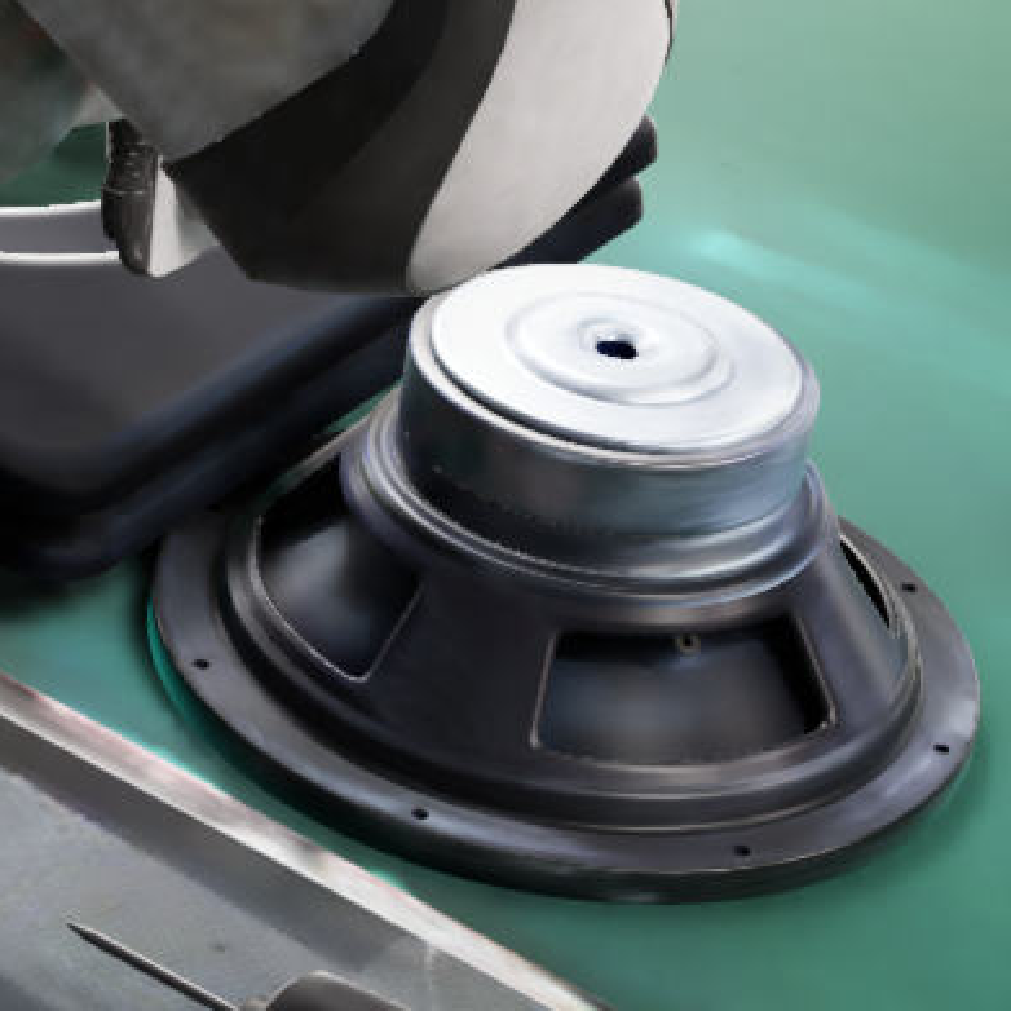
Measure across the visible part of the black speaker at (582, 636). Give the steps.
Physical size ≈ 16.0 cm
Edges: (377, 406), (806, 886)
Apparent size = √((806 - 377)² + (886 - 406)²) = 644 px
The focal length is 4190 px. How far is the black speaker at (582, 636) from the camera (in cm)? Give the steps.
Depth = focal length · physical size / apparent size = 4190 · 16.0 / 644 = 104.1 cm
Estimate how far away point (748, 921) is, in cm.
96.0
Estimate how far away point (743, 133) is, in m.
1.344
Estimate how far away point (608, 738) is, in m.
0.977
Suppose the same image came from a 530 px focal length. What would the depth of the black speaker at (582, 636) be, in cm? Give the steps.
Depth = focal length · physical size / apparent size = 530 · 16.0 / 644 = 13.2 cm
